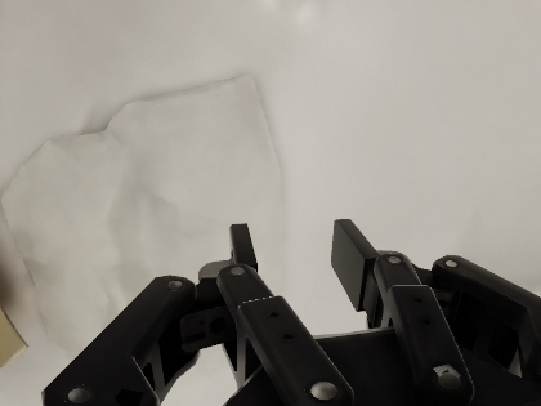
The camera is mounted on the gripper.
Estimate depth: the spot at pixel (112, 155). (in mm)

249

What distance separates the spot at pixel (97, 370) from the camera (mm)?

80

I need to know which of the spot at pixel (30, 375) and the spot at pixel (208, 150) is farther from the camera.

spot at pixel (30, 375)

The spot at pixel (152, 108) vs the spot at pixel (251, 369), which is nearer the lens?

spot at pixel (251, 369)

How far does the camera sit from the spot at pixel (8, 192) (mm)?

245

